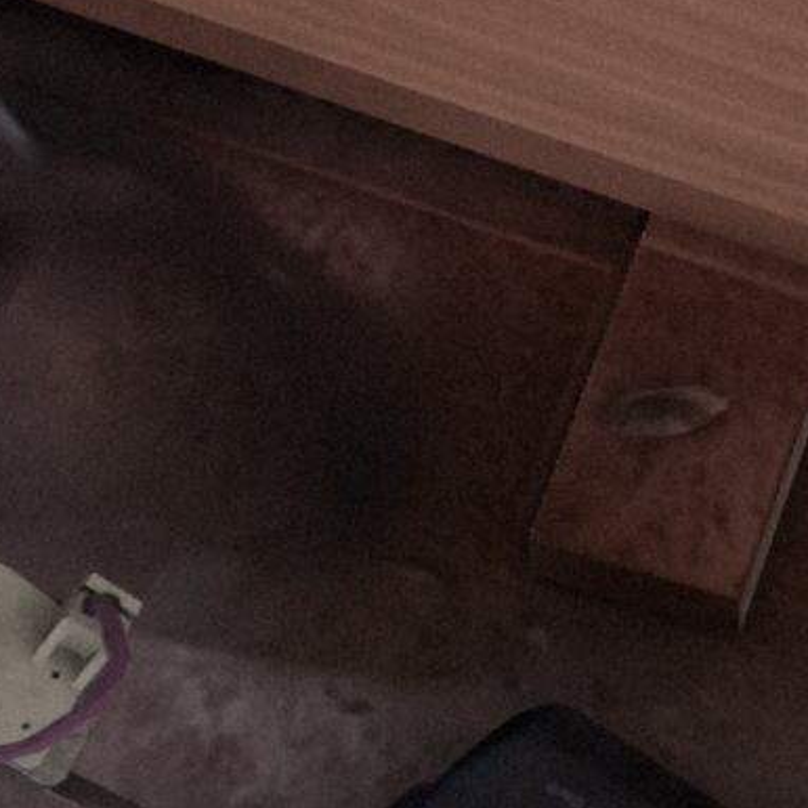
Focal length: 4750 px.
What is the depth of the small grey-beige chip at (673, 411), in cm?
179.1
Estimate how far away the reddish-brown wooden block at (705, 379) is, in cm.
188.2
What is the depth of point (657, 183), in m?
1.808
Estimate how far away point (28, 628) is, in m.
1.536
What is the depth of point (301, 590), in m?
1.779
